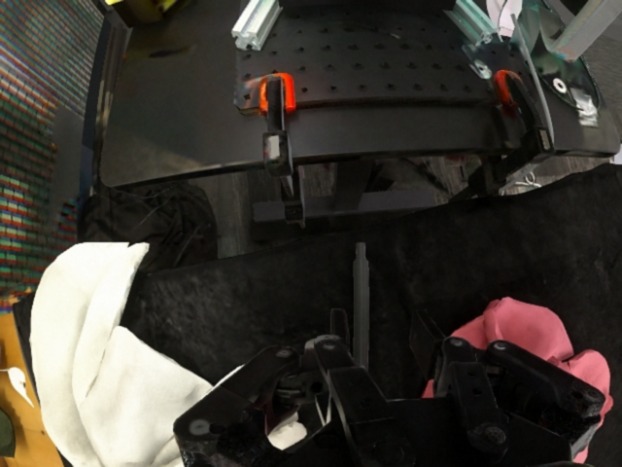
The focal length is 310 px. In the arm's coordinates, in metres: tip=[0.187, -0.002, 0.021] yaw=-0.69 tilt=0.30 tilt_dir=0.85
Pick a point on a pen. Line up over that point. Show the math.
Pen: at (360, 319)
Going straight down, the gripper lands at: (368, 318)
Error right in the picture ≈ -0.005 m
Error up in the picture ≈ 0.000 m
Picture right, in the arm's axes = (cos(yaw), sin(yaw)) = (cos(-0.69), sin(-0.69)) = (0.771, -0.637)
Picture up, in the arm's axes = (-sin(yaw), cos(yaw)) = (0.637, 0.771)
Move = error right × picture right + error up × picture up = -0.005 × (0.771, -0.637) + 0.000 × (0.637, 0.771) = (-0.004, 0.003) m
New position = tip + move = (0.187, -0.002) + (-0.004, 0.003) = (0.183, 0.001) m
Length of the move = √((-0.004)² + 0.003²) = 0.005 m
Lined up already (within 0.02 m)? 0.005 < 0.02, so yes
